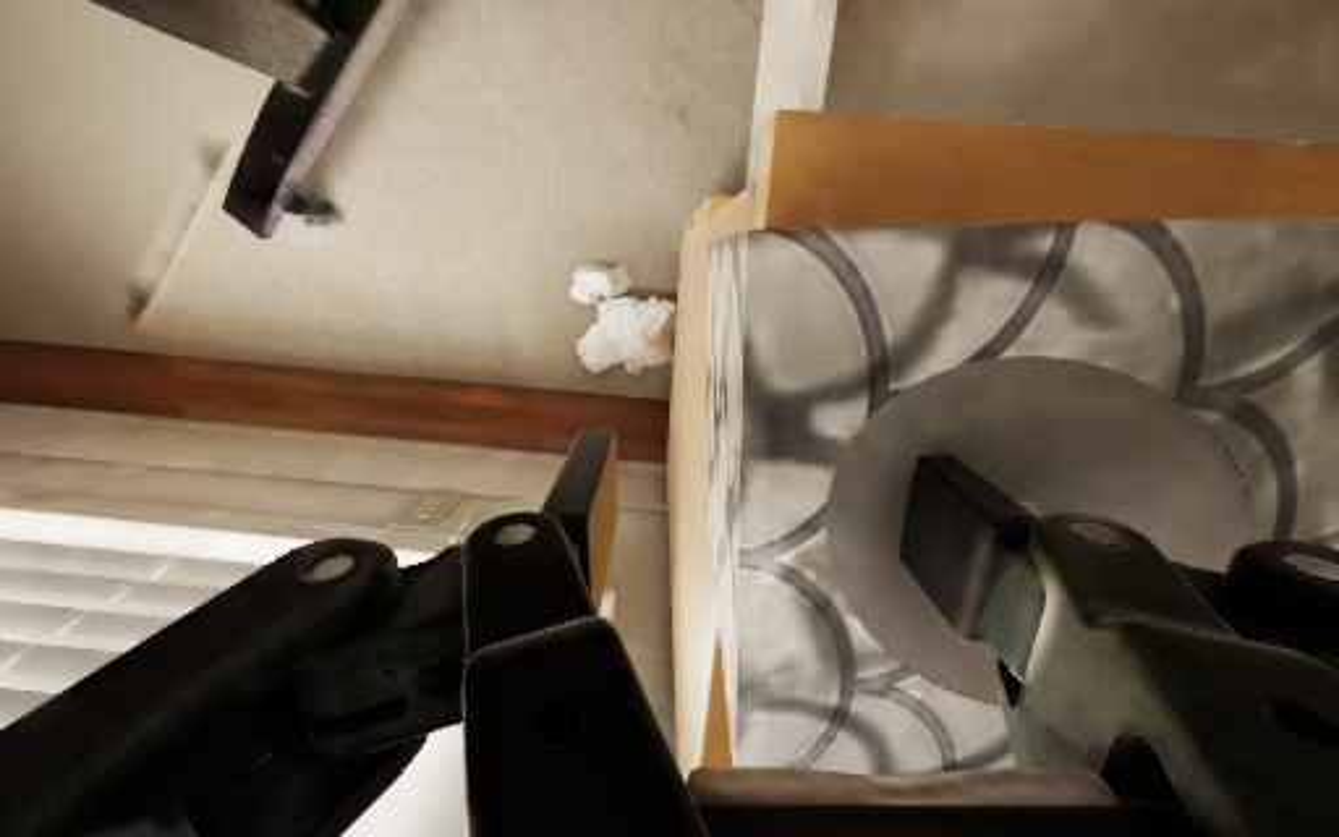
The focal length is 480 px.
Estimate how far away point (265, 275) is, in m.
0.955
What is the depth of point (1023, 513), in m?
0.067
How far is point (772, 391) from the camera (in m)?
0.078
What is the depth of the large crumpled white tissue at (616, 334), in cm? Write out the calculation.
Real size ≈ 16.7 cm
Edge pixels: (585, 334), (672, 334)
Size in pixels = 672 − 585 = 87 px
Distance = focal length × real size ÷ size in pixels = 480 × 16.7 ÷ 87 = 92.1 cm
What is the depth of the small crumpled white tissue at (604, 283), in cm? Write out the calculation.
Real size ≈ 10.8 cm
Edge pixels: (575, 283), (632, 283)
Size in pixels = 632 − 575 = 57 px
Distance = focal length × real size ÷ size in pixels = 480 × 10.8 ÷ 57 = 90.9 cm
